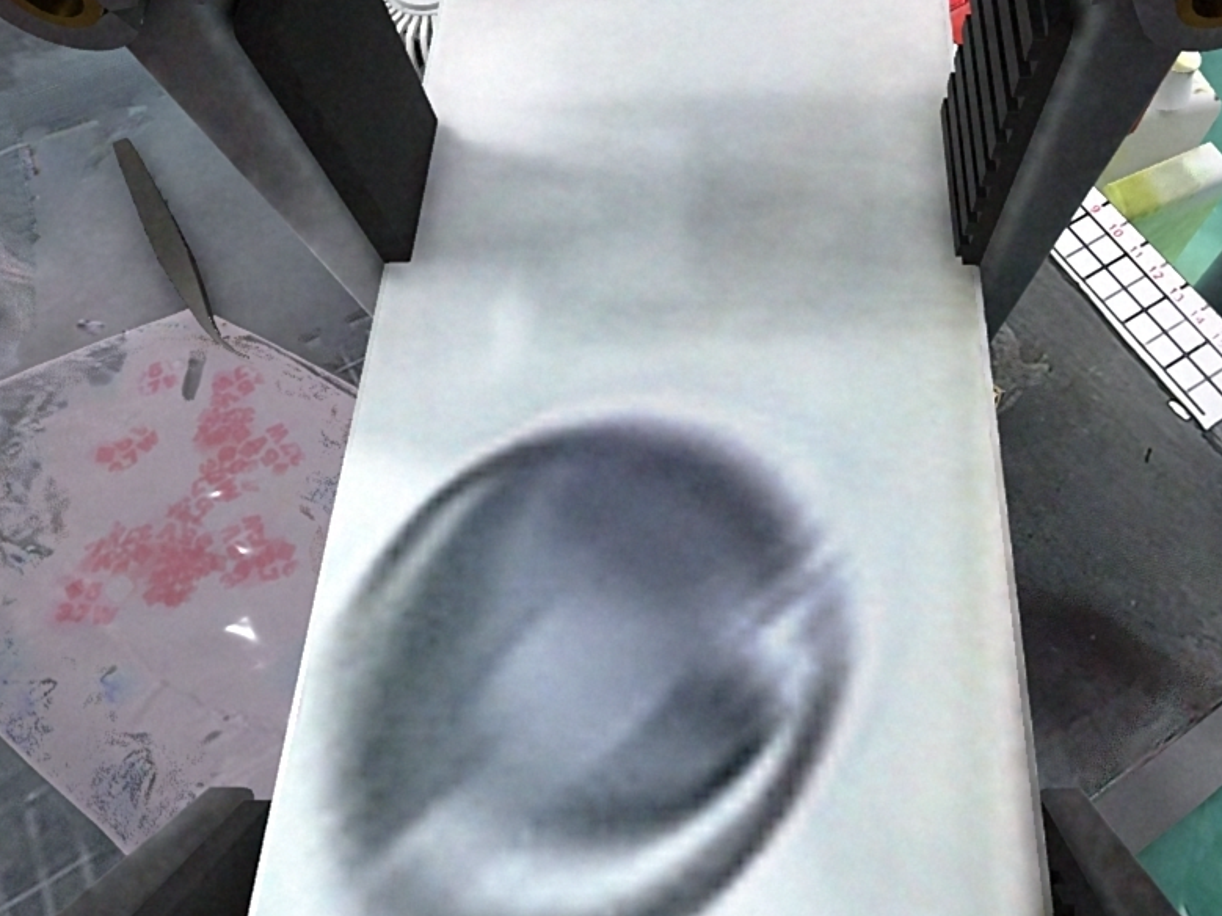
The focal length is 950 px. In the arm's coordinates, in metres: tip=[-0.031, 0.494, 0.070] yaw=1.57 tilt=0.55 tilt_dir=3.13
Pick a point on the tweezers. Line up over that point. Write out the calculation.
Tweezers: at (170, 256)
Going straight down, the gripper lands at: (675, 829)
Offset right in the image: about -0.183 m
Offset up in the image: about 0.173 m
Image right, in the arm's axes = (cos(yaw), sin(yaw)) = (cos(1.57), sin(1.57)) = (0.001, 1.000)
Image up, in the arm's axes = (-sin(yaw), cos(yaw)) = (-1.000, 0.001)
Move = offset right * image right + offset up * image up = -0.183 * (0.001, 1.000) + 0.173 * (-1.000, 0.001) = (-0.173, -0.183) m
New position = tip + move = (-0.031, 0.494) + (-0.173, -0.183) = (-0.204, 0.311) m
Distance to move = sqrt((-0.173)^2 + (-0.183)^2) = 0.252 m
Lined up to begin with (within 0.02 m)? 0.252 >= 0.02, so no
